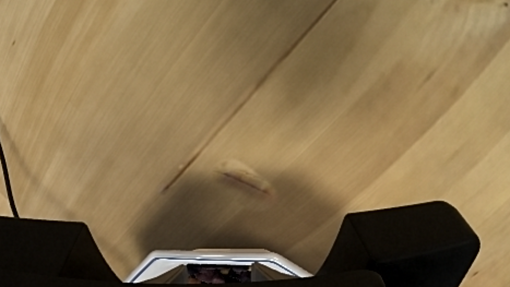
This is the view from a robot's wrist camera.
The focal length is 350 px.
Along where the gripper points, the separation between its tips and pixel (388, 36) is 6.1 centimeters.
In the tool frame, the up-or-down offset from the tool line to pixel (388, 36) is 9.4 centimeters up.
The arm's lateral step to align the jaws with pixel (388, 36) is 9.0 centimeters to the right.
